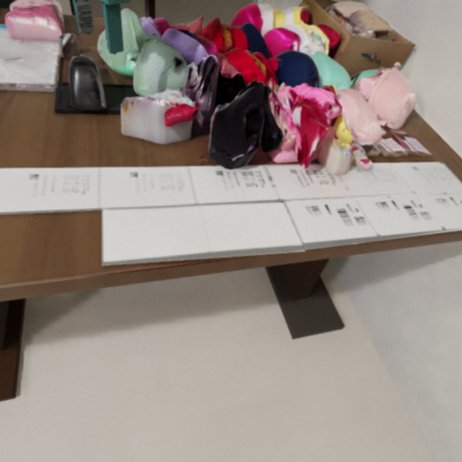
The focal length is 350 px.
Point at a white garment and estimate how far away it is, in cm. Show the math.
Location: (184, 107)
Edge pixels: (127, 135), (216, 88)
Apparent span = √((216 − 127)² + (135 − 88)²) = 101 px
Actual span ≈ 19.7 cm
Distance = focal length × actual span / apparent span = 350 × 19.7 / 101 = 68.3 cm
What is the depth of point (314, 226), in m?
0.61
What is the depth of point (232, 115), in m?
0.64
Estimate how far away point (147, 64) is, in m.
0.70
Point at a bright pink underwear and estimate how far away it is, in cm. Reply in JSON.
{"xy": [324, 101], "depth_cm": 66.8}
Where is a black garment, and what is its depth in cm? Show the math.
Location: (246, 122)
Edge pixels: (240, 167), (254, 80)
Apparent span = √((254 − 240)² + (167 − 80)²) = 88 px
Actual span ≈ 15.8 cm
Distance = focal length × actual span / apparent span = 350 × 15.8 / 88 = 62.8 cm
